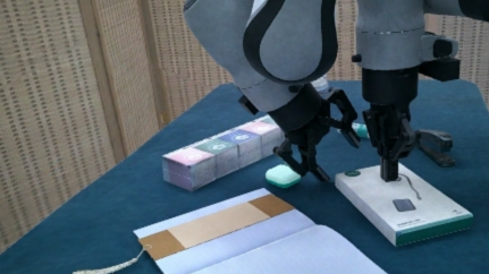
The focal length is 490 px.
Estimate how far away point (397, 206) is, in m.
0.648
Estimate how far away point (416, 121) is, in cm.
101.6
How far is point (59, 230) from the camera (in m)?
0.695
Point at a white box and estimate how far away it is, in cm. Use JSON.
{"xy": [403, 198], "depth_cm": 66.7}
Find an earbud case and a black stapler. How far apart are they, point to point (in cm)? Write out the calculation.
Earbud case: pixel (280, 179), depth ≈ 76.2 cm
Black stapler: pixel (439, 143), depth ≈ 79.8 cm
Offset across the image ≈ 26.7 cm
Depth offset = 79.8 - 76.2 = 3.6 cm
Total distance = sqrt(offset across the image^2 + depth offset^2) = sqrt(26.7^2 + 3.6^2) = 26.9 cm
